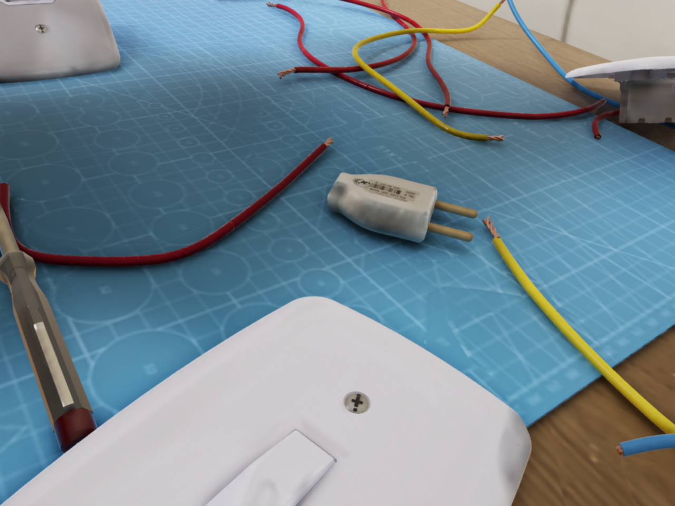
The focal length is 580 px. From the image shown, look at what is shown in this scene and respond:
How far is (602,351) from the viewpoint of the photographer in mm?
203

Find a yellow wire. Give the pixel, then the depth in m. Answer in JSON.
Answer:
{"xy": [442, 126], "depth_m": 0.335}

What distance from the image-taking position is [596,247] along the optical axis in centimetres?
25.5

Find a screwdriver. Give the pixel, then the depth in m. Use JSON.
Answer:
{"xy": [74, 404], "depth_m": 0.149}

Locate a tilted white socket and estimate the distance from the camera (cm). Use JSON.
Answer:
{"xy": [645, 83], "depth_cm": 36.2}

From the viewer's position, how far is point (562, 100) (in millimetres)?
397

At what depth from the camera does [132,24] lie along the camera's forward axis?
425 millimetres

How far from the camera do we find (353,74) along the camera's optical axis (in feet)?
1.289

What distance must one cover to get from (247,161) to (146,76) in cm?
11.9

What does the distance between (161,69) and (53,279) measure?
0.673 feet

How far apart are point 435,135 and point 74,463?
0.857ft

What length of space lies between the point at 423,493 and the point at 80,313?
0.415 ft

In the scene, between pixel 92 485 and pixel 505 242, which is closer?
pixel 92 485

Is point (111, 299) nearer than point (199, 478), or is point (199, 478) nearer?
point (199, 478)

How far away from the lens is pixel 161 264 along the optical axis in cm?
21.4

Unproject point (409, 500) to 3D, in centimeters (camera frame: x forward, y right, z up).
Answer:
(12.2, 1.5, -5.2)

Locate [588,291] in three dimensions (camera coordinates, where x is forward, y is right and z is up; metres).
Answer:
(0.229, 0.100, -0.015)

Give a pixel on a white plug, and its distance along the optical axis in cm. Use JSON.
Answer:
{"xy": [377, 197], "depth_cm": 24.1}

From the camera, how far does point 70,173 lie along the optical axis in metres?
0.256

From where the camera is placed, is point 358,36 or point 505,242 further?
point 358,36

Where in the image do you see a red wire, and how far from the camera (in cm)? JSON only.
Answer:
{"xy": [533, 117], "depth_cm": 36.2}

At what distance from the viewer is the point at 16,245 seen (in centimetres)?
20.4
